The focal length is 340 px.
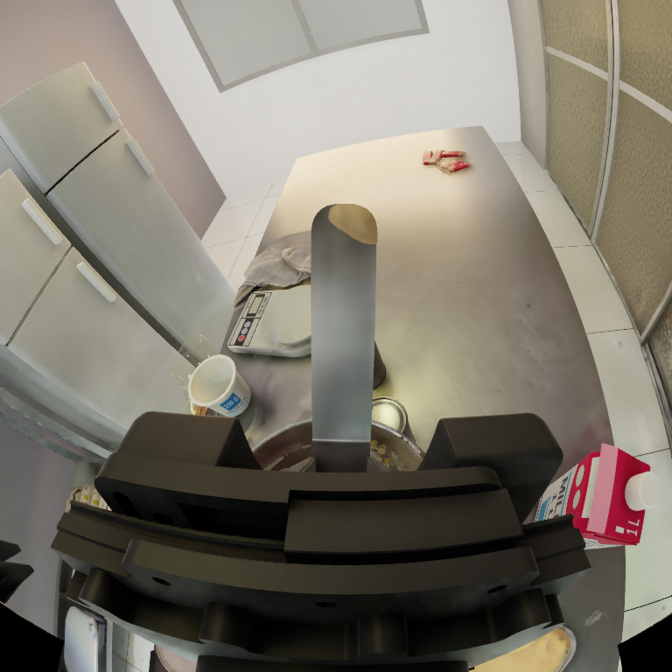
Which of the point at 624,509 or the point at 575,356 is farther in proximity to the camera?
the point at 575,356

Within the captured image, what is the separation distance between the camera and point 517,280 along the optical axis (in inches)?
22.49

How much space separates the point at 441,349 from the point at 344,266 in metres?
0.437

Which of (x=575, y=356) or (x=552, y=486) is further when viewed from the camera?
(x=575, y=356)

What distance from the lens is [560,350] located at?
0.468 meters

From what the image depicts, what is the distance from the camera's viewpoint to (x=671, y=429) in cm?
88.8

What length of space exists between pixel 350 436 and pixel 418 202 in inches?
30.30

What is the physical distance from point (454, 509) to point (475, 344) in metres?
0.534

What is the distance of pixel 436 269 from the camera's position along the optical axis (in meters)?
0.646

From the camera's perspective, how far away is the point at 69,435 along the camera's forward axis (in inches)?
42.67

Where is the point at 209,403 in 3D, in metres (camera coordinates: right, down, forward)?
(-0.203, 0.109, 0.518)

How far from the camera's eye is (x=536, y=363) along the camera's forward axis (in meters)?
0.471

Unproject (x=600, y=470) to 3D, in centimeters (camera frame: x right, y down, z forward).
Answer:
(20.6, 10.4, 19.6)

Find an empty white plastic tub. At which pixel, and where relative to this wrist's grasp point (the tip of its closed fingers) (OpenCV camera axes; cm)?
[235, 390], offset (-16.8, 2.9, 38.9)

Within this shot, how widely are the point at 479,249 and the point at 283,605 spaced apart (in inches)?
28.05

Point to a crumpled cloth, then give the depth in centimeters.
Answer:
(287,260), 76.8 centimeters

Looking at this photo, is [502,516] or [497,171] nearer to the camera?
[502,516]

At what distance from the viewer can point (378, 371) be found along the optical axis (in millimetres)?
515

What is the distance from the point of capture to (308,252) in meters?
0.754

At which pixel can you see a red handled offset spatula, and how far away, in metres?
[331,283], 0.143 metres
